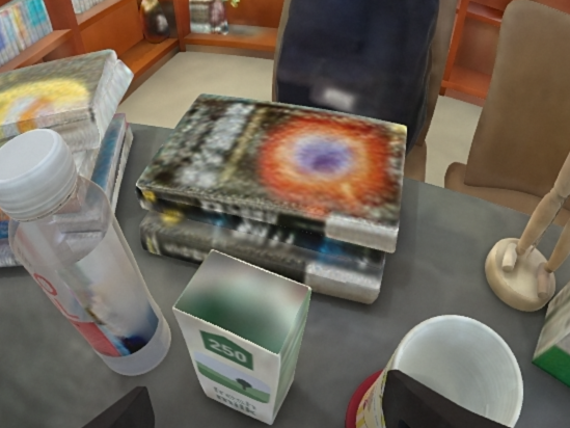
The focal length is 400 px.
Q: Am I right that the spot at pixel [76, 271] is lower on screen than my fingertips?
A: no
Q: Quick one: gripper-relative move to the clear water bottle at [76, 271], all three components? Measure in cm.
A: left 8.9, up 0.4, forward 7.7
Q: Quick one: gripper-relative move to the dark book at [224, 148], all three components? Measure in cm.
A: left 3.0, up 3.1, forward 28.8
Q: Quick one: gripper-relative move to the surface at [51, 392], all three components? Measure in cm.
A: left 16.7, down 12.9, forward 12.9
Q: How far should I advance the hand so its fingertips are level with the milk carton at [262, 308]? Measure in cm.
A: 6.5
